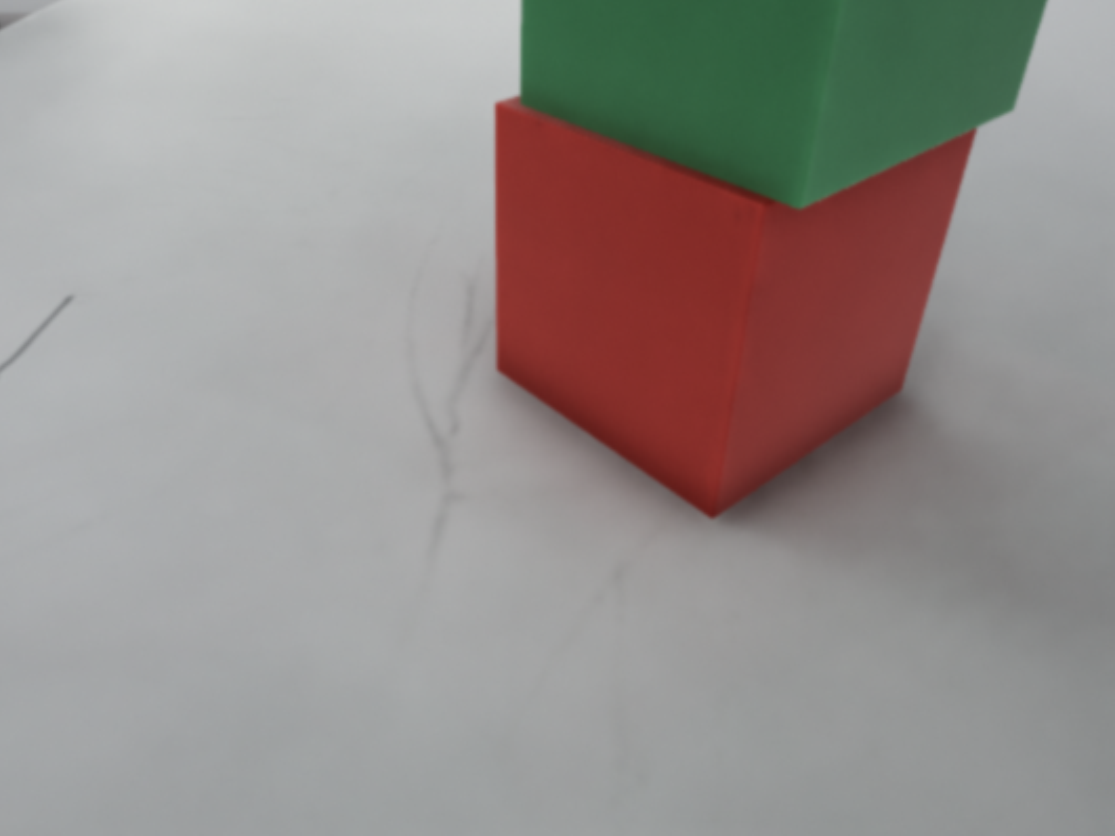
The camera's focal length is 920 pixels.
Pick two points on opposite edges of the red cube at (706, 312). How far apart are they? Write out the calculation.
Actual size ≈ 6.9 cm
Endpoints: (495, 297), (919, 329)
Apparent size = √((919 - 495)² + (329 - 297)²) = 425 px
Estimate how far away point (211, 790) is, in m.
0.102
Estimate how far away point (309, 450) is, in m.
0.150
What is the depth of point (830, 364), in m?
0.136
